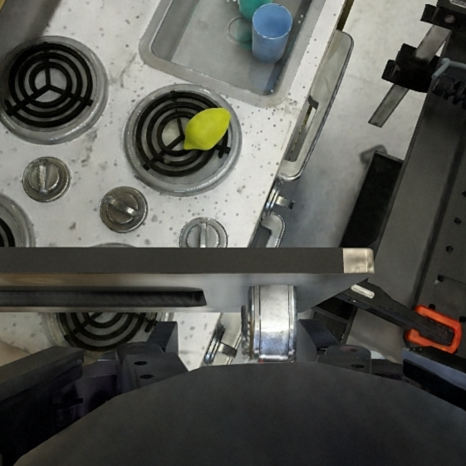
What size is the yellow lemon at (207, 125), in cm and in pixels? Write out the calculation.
Physical size ≈ 4.4 cm
Opposite edges: (206, 150), (208, 108)
Apparent size = √((208 - 206)² + (150 - 108)²) = 42 px
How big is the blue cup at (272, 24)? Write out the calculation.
Physical size ≈ 7.4 cm
Opposite edges: (272, 3), (272, 63)
Apparent size = 63 - 3 = 60 px
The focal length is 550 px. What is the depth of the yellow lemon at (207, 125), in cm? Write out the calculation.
Distance from the camera = focal length · physical size / apparent size = 550 · 4.4 / 42 = 57.6 cm
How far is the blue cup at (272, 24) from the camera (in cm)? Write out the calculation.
Distance from the camera = focal length · physical size / apparent size = 550 · 7.4 / 60 = 67.8 cm
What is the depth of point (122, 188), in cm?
61.0
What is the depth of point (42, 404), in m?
0.120
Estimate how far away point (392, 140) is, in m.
1.225
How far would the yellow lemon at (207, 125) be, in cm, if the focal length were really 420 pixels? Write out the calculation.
Distance from the camera = focal length · physical size / apparent size = 420 · 4.4 / 42 = 44.0 cm
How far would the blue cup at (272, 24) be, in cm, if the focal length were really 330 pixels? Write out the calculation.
Distance from the camera = focal length · physical size / apparent size = 330 · 7.4 / 60 = 40.7 cm
